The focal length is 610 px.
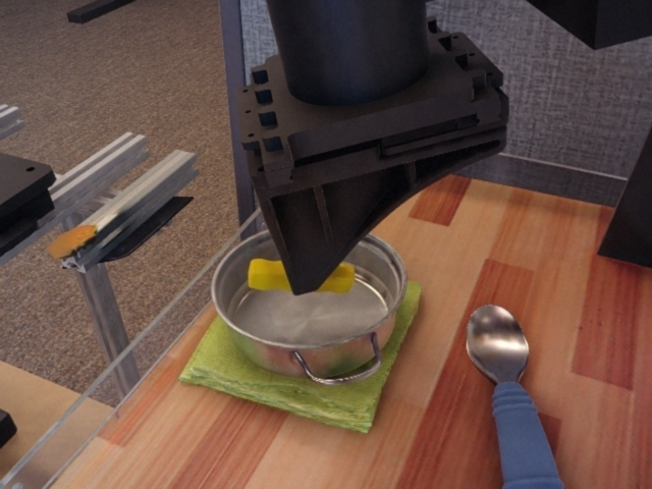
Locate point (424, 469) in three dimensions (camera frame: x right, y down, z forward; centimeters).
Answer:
(4.3, 9.7, 26.4)

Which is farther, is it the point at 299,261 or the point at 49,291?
the point at 49,291

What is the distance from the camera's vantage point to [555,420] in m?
0.28

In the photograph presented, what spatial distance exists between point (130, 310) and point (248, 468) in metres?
0.90

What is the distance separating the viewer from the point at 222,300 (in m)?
0.30

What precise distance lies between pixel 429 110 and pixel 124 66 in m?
2.01

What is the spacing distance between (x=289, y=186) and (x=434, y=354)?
0.13m

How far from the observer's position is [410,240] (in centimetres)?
39.2

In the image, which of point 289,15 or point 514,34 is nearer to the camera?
point 289,15

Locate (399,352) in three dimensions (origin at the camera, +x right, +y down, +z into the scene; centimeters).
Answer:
(3.8, 5.6, 31.7)

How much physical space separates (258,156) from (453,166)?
0.253ft

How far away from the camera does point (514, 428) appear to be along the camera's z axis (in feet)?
0.85

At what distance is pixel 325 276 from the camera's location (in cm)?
29.0

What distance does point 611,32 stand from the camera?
19.9 centimetres

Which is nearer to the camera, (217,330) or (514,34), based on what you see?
(217,330)

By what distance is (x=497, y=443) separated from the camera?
0.27m

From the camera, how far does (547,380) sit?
0.987ft

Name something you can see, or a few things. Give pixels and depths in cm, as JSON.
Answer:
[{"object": "yellow wavy stick", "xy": [270, 278], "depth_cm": 29.0}, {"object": "spoon", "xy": [488, 336], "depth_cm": 32.0}]
